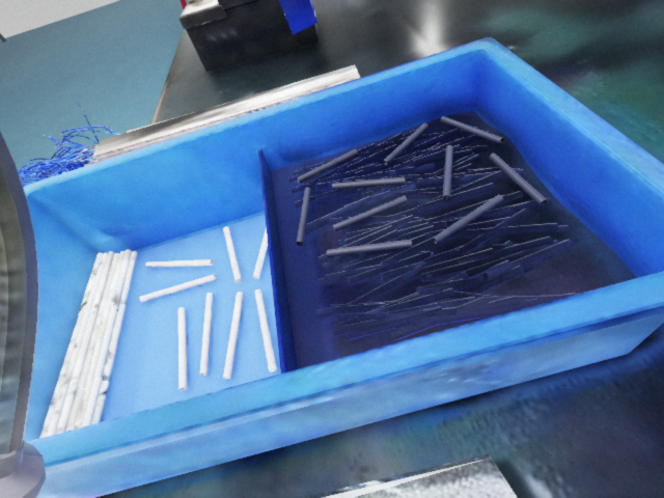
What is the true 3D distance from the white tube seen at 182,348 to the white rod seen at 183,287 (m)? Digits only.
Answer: 0.053
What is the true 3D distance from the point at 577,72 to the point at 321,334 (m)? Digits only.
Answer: 0.376
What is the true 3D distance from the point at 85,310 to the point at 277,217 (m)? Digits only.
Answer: 0.167
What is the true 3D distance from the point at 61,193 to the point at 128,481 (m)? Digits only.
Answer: 0.204
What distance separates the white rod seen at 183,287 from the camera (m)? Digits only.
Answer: 0.274
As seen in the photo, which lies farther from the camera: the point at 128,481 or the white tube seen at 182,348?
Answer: white tube seen at 182,348
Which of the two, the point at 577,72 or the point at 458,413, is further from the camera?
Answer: point at 577,72
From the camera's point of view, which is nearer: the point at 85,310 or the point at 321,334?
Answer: point at 321,334
